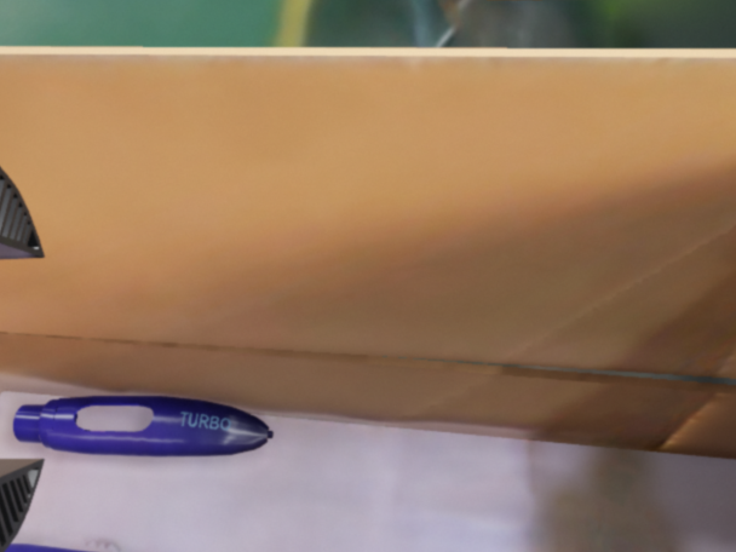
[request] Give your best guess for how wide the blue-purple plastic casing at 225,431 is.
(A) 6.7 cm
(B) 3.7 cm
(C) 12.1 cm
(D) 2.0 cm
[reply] B
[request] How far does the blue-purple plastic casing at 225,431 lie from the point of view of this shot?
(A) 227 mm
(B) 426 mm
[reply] B
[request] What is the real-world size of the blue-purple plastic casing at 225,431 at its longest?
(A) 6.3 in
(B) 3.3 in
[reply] A
